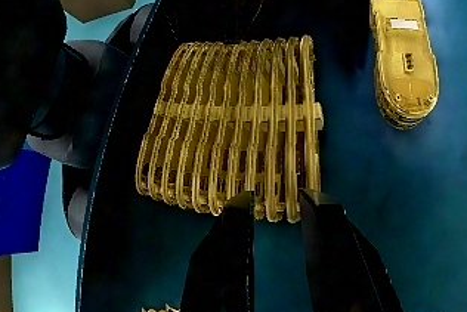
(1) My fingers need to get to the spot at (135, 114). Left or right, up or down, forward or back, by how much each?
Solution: Left by 10.1 cm; up by 0.8 cm; forward by 9.5 cm
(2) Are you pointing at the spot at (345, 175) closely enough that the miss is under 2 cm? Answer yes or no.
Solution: No
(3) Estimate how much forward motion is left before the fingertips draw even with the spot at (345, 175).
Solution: 3.8 cm
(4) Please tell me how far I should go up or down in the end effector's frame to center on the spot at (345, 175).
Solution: Down by 1.3 cm
